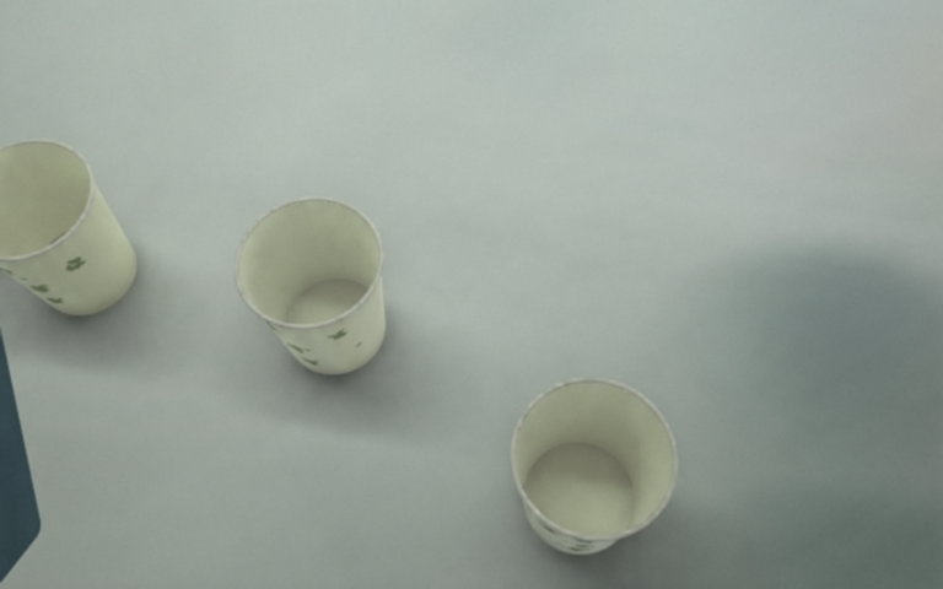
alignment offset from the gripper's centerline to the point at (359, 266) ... left: 8.5 centimetres / down: 14.2 centimetres
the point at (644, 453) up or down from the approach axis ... down
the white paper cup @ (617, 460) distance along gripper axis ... 35.2 centimetres
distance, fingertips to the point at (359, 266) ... 44.7 centimetres
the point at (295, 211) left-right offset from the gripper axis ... left: 11.2 centimetres
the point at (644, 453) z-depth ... 44.2 centimetres
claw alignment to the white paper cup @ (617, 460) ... right: 6.0 centimetres / down: 22.7 centimetres
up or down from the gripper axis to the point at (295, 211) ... down
